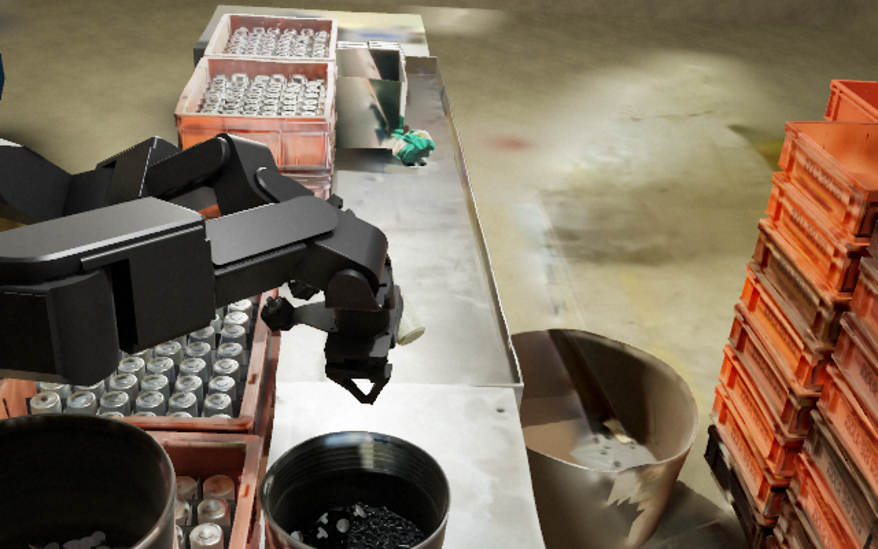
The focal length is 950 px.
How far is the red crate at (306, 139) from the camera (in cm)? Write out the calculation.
Actual span: about 31.1 cm
Opposite edges: (174, 111), (334, 119)
Span in the image = sqrt((334 - 174)^2 + (119 - 111)^2) = 160 px
Distance from the camera = focal length * actual span / span in the image = 950 * 31.1 / 160 = 184.7 cm
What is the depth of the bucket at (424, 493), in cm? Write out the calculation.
Actual span: about 21.9 cm
Opposite edges: (260, 489), (449, 489)
Span in the image = 449 - 260 = 189 px
Distance from the camera = focal length * actual span / span in the image = 950 * 21.9 / 189 = 110.1 cm
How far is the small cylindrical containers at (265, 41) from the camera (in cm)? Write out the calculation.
Actual span: about 24.3 cm
Opposite edges: (230, 40), (326, 44)
Span in the image = sqrt((326 - 230)^2 + (44 - 40)^2) = 96 px
Distance from the camera = focal length * actual span / span in the image = 950 * 24.3 / 96 = 240.5 cm
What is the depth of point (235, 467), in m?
1.069
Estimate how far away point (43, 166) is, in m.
1.254
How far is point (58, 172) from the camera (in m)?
1.275
